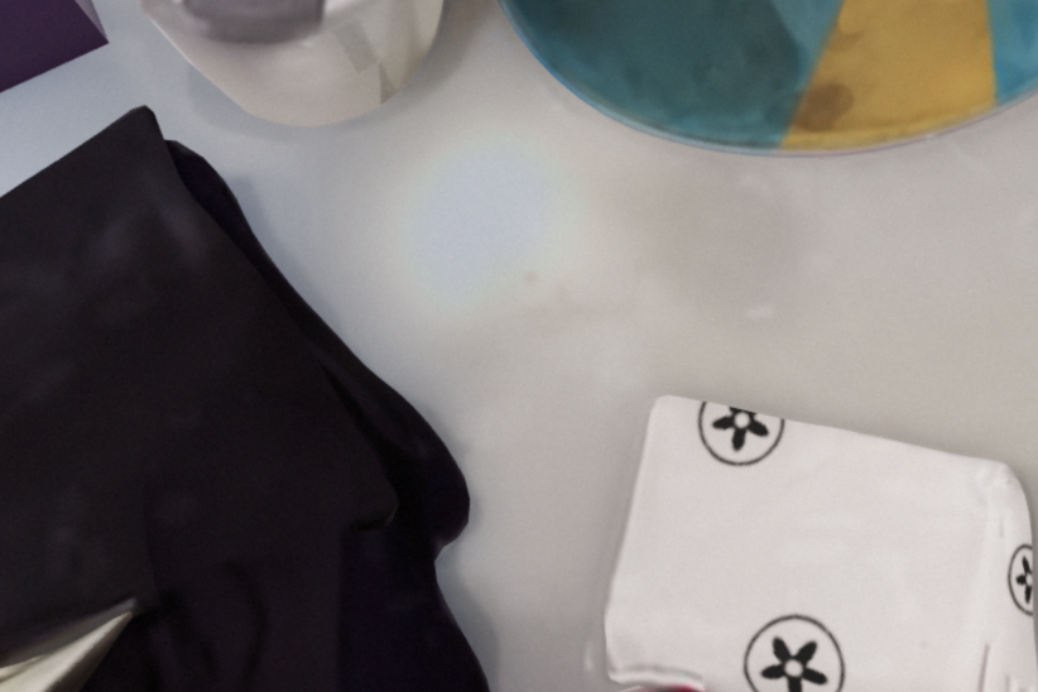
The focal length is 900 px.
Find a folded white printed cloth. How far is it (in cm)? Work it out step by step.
Location: (826, 581)
Edge pixels: (618, 545), (1035, 646)
Apparent size = √((1035 − 618)² + (646 − 545)²) = 429 px
Physical size ≈ 12.9 cm
Depth = focal length × physical size ÷ apparent size = 900 × 12.9 ÷ 429 = 27.1 cm
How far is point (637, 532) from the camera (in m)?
0.278
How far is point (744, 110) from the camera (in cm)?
30.5
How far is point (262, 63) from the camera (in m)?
0.267
